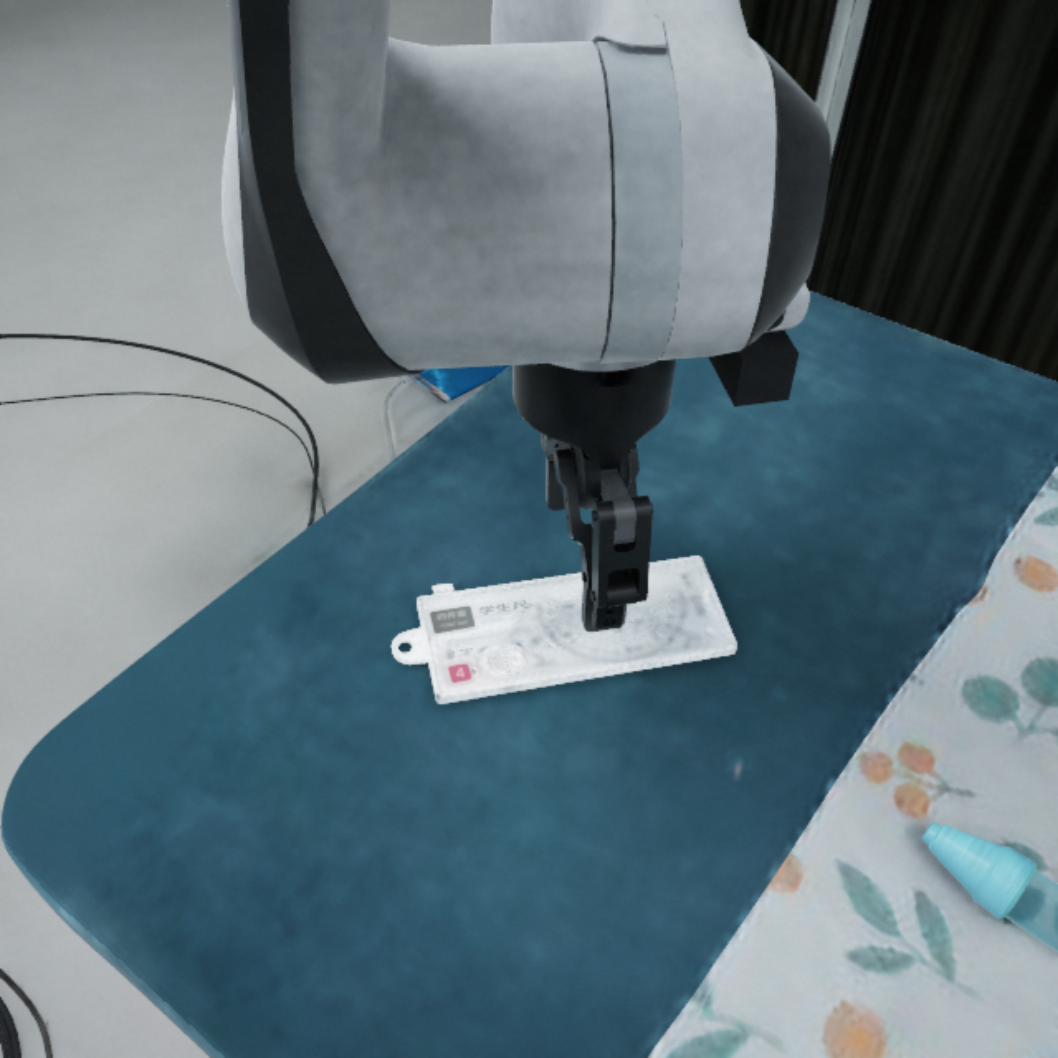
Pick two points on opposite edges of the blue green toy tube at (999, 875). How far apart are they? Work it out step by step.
Physical size ≈ 3.1 cm
Opposite edges: (982, 907), (1014, 851)
Apparent size = √((1014 - 982)² + (907 - 851)²) = 64 px
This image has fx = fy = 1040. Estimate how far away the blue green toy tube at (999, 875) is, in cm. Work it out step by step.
Depth = focal length × physical size / apparent size = 1040 × 3.1 / 64 = 50.4 cm
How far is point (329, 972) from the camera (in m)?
0.478
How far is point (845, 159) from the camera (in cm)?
127.1
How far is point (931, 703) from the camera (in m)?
0.585
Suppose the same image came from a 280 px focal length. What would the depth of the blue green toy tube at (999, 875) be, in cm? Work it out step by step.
Depth = focal length × physical size / apparent size = 280 × 3.1 / 64 = 13.6 cm
